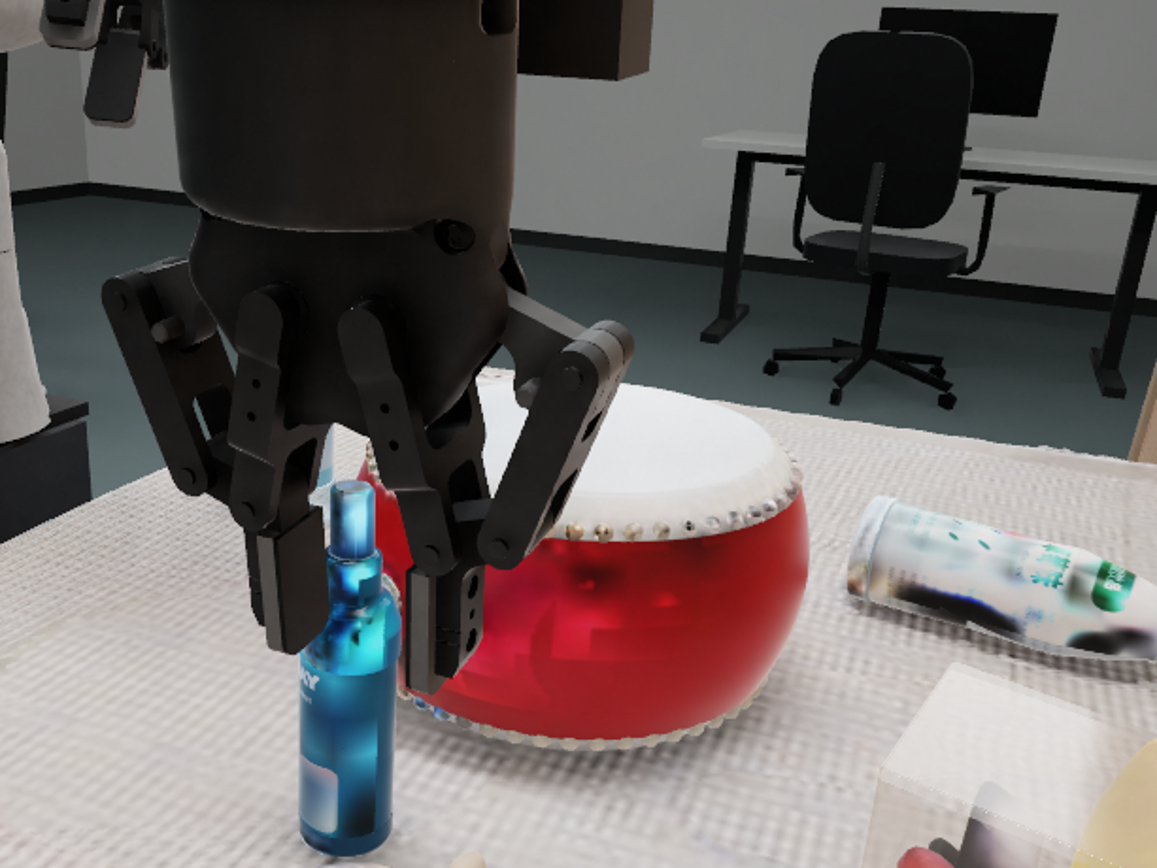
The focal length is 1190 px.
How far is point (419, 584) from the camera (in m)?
0.293
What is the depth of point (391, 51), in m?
0.225
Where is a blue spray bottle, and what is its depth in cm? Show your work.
Pixel: (338, 808)
Edges: (298, 699), (396, 704)
Size in the image = sqrt((396 - 298)^2 + (704 - 699)^2) = 98 px
Physical size: about 3.8 cm
Distance = focal length * physical size / size in the image = 1190 * 3.8 / 98 = 46.1 cm
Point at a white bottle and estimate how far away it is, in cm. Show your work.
Pixel: (1048, 578)
Edges: (995, 635), (1023, 536)
Size in the image = sqrt((1023 - 995)^2 + (635 - 536)^2) = 103 px
Physical size: about 5.9 cm
Distance = focal length * physical size / size in the image = 1190 * 5.9 / 103 = 68.2 cm
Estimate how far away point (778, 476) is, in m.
0.564
